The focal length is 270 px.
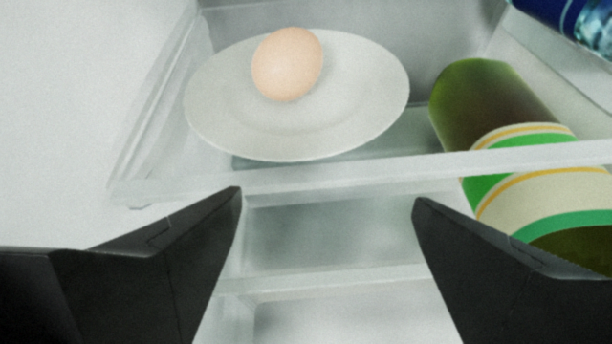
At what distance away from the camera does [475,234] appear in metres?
0.075

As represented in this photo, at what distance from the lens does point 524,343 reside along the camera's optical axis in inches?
2.37

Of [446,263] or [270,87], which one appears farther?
[270,87]

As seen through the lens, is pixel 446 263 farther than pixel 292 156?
No

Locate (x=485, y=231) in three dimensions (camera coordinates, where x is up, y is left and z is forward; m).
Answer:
(-0.017, -0.052, 0.077)

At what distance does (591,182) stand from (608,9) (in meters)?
0.128

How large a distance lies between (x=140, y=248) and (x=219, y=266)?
0.115 ft

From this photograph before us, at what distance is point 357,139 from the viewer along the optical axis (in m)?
0.149

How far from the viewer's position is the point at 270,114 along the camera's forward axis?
7.26 inches

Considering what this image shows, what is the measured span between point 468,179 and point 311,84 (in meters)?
0.225

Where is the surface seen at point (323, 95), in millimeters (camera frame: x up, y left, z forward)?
(56, -13, 194)

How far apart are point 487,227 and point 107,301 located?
94 millimetres

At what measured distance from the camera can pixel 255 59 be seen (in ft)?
0.539

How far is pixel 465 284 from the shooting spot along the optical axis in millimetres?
78

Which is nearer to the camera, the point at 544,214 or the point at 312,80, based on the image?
the point at 312,80

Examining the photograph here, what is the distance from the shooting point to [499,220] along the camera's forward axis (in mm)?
251

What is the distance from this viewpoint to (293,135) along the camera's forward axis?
16.3 centimetres

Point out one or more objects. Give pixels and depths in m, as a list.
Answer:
- brown egg [273,61]: 0.158 m
